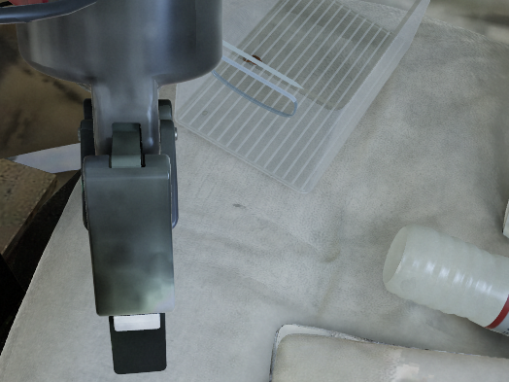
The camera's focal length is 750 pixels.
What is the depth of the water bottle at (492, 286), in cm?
63.9
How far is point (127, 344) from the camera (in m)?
0.303
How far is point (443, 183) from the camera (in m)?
0.729
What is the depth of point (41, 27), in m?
0.250
